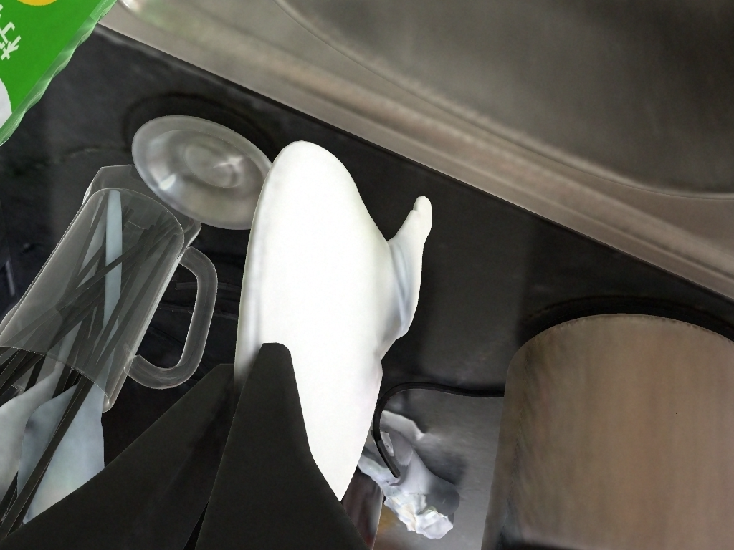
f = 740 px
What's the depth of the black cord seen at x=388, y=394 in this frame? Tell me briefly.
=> Around 56.6 cm.
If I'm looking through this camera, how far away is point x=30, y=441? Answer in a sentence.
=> It's about 37.5 cm away.
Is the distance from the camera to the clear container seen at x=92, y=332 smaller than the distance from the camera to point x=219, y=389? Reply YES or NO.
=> NO
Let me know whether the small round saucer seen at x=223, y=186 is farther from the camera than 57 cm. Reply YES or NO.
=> NO
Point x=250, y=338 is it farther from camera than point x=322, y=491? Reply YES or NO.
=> YES
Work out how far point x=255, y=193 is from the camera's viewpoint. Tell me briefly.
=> 42.4 cm.
